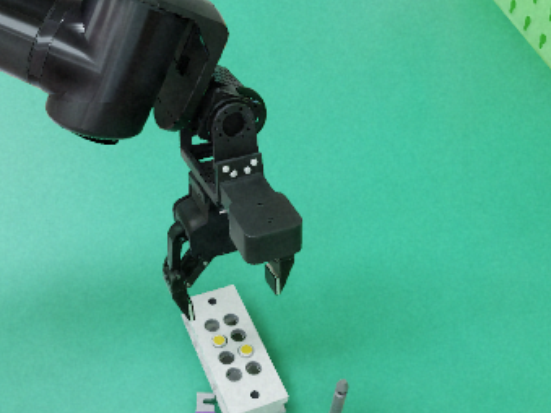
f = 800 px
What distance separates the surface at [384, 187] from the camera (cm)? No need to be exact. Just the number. 104
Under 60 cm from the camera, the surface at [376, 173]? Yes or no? No.
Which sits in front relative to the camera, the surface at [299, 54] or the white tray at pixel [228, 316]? white tray at pixel [228, 316]
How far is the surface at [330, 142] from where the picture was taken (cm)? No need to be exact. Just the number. 109
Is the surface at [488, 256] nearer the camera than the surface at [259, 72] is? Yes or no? Yes.
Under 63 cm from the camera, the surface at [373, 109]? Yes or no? No.
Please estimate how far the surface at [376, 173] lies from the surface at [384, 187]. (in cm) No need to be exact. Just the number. 3
